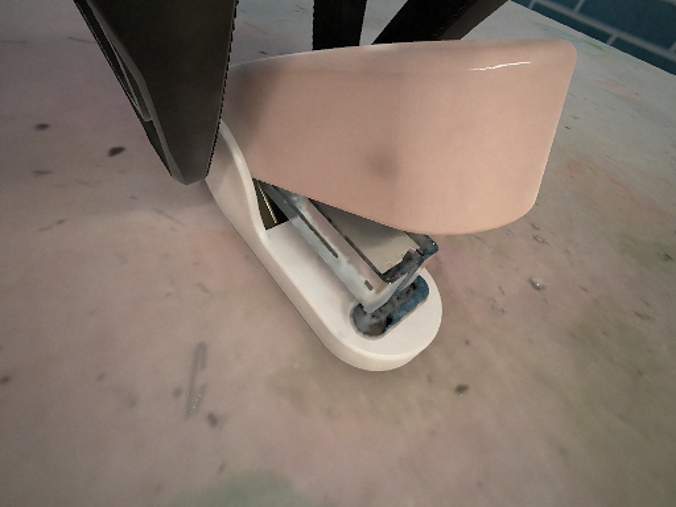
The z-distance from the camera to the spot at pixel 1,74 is 9.1 cm.
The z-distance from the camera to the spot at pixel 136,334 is 5.4 cm.
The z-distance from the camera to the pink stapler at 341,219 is 5.3 cm.
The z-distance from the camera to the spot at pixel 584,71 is 22.9 cm.
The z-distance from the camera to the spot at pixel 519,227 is 9.5 cm.
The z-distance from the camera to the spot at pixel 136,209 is 7.0 cm.
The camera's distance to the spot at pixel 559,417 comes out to 5.9 cm.
